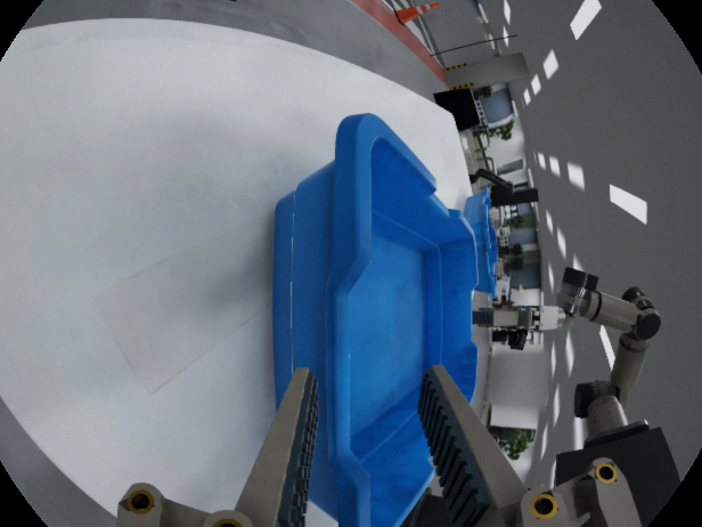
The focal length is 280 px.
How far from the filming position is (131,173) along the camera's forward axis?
3.58 inches

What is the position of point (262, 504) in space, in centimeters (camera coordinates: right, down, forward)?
(-1.7, 4.7, 3.7)

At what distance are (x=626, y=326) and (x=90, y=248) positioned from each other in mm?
784

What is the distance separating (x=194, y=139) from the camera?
118 millimetres

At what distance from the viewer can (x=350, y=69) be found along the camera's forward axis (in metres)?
0.263

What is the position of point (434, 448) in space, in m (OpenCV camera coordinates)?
(0.025, 0.056, 0.068)

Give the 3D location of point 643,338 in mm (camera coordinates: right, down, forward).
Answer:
(691, 178, 370)

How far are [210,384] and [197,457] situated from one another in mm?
42

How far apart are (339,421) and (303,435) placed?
3.8 cm

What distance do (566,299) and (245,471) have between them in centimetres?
61.6

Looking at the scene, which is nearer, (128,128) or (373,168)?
(128,128)

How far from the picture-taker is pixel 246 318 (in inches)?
5.62

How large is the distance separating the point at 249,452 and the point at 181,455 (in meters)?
0.044

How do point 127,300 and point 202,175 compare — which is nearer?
point 127,300

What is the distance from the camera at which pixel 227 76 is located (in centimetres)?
13.2

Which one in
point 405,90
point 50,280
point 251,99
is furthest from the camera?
point 405,90

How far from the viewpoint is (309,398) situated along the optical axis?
0.243ft

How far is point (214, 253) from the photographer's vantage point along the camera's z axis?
0.129 meters

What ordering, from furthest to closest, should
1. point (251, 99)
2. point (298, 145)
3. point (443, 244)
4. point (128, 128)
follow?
point (443, 244), point (298, 145), point (251, 99), point (128, 128)

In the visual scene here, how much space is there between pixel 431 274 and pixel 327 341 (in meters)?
0.305

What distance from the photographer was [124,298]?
8.8 cm

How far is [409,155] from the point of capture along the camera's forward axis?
151 millimetres
